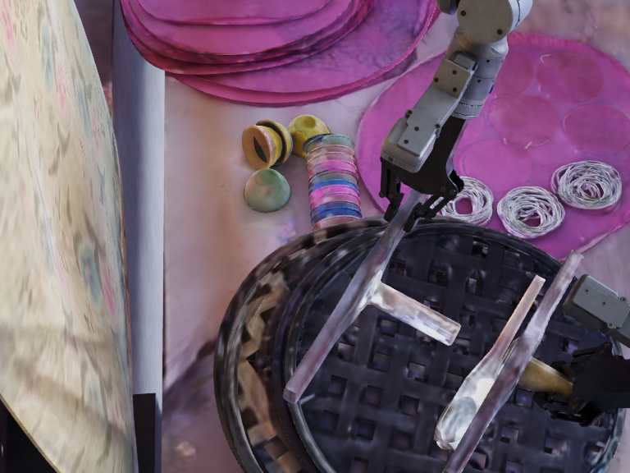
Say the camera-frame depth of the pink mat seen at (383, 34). 212 cm.
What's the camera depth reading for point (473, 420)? Somewhere near 161 cm.
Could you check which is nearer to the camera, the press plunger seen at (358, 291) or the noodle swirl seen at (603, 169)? The press plunger is nearer the lens.
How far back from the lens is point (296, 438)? The camera is 167 cm from point (296, 438).
